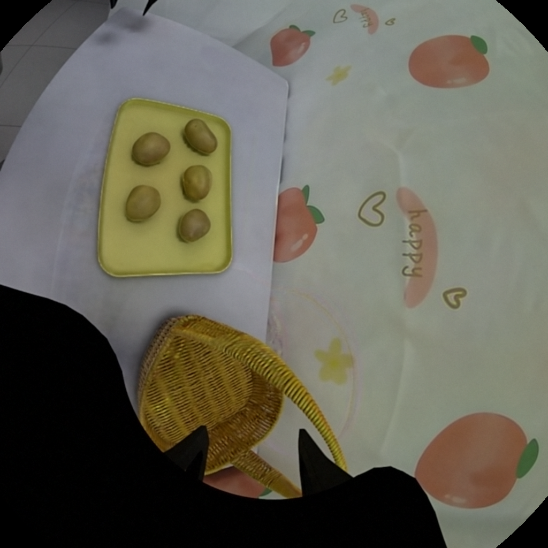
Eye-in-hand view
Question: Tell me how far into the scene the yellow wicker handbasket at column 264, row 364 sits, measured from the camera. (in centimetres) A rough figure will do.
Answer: Around 18 cm.

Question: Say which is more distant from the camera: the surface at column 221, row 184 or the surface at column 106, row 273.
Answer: The surface at column 221, row 184.

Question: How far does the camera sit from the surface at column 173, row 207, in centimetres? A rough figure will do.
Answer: Around 35 cm.

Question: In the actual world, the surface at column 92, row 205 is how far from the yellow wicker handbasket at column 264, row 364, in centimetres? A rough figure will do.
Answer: Around 32 cm.

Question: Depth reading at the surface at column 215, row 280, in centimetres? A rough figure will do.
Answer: Around 40 cm.

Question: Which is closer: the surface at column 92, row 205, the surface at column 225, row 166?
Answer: The surface at column 92, row 205.

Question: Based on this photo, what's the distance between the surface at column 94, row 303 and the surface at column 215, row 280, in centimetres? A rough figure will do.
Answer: Around 20 cm.

